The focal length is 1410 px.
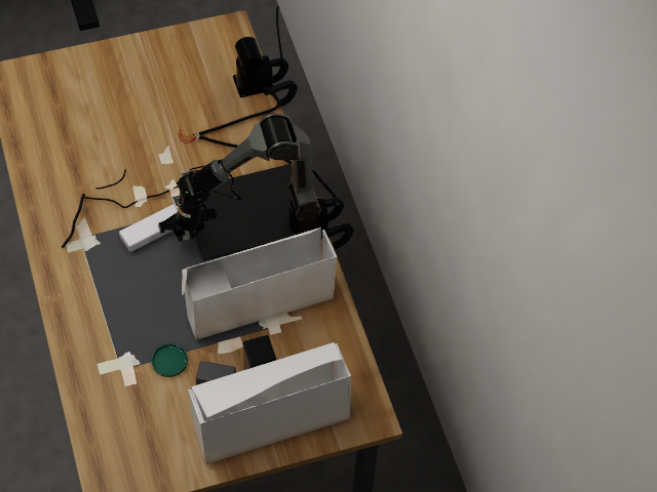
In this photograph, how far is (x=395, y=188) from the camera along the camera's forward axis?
3.95 metres

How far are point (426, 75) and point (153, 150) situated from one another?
775 millimetres

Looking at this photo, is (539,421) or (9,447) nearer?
(539,421)

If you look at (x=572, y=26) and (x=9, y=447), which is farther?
(x=9, y=447)

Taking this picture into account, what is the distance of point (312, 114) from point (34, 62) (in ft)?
3.75

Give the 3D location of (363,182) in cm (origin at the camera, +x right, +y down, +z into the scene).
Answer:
(10.9, -19.4, 432.5)

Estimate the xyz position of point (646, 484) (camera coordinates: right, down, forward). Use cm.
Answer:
(59.4, 44.6, 263.2)

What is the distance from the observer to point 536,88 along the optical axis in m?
2.70

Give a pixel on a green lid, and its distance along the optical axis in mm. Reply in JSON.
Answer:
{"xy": [175, 359], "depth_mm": 3355}

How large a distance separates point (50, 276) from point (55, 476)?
0.77 meters

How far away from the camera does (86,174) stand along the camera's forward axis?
3644mm

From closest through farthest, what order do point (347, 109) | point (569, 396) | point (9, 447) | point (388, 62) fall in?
point (569, 396), point (388, 62), point (9, 447), point (347, 109)

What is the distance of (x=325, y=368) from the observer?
3248mm

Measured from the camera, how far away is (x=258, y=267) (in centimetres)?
336.6

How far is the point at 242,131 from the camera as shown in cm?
373.6

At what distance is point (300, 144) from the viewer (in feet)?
10.59

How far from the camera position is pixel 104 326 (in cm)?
340.1

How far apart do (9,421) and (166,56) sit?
1149 mm
